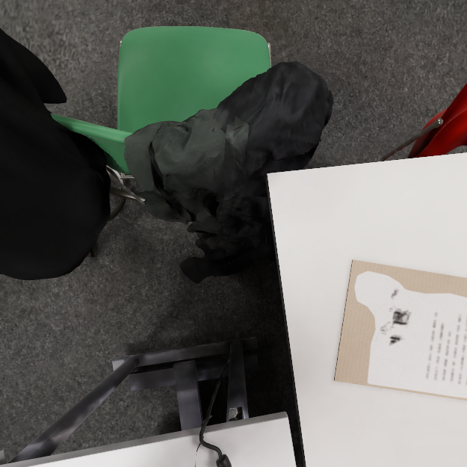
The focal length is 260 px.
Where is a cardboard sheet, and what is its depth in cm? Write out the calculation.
Position in the image: (382, 332)
Endpoints: (412, 392), (430, 272)
Apparent span = √((430 - 412)² + (392 - 272)²) = 121 px
Real span ≈ 21.6 cm
Depth = focal length × real span / apparent span = 260 × 21.6 / 121 = 46.4 cm
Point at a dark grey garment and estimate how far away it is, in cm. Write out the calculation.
Position in the image: (187, 173)
Endpoints: (138, 192), (244, 162)
Apparent span = √((244 - 138)² + (192 - 162)²) = 110 px
Real span ≈ 19.1 cm
Depth = focal length × real span / apparent span = 260 × 19.1 / 110 = 45.1 cm
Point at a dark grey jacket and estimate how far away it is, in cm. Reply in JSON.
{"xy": [288, 93], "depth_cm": 44.7}
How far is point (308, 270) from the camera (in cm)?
46.9
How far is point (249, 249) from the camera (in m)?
1.08
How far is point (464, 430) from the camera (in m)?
0.47
